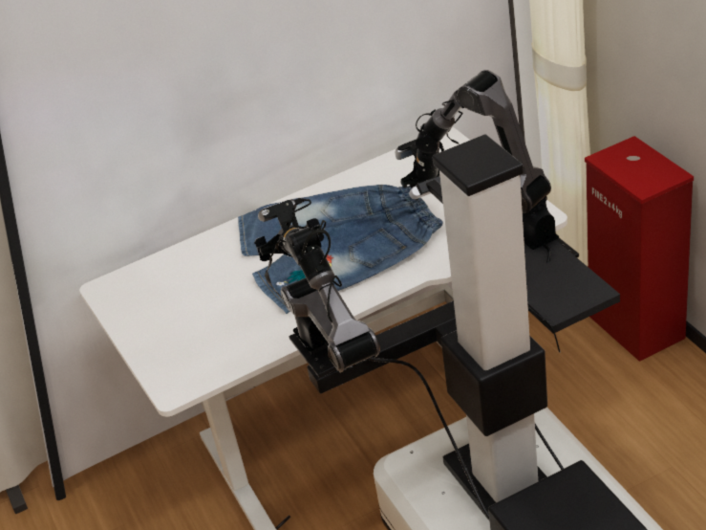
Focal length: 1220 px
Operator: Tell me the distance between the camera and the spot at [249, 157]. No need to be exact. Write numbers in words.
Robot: three hundred forty-five centimetres
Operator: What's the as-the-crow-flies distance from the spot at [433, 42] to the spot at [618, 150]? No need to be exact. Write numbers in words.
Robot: sixty-four centimetres
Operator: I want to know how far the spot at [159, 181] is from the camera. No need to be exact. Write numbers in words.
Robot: three hundred thirty-four centimetres
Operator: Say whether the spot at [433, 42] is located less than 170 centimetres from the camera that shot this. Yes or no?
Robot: no
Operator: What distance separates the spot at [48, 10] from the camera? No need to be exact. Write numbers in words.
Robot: two hundred ninety-four centimetres
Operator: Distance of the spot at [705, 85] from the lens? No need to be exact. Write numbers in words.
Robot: three hundred thirty-two centimetres
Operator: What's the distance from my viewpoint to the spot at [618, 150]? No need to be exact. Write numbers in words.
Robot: three hundred sixty-six centimetres
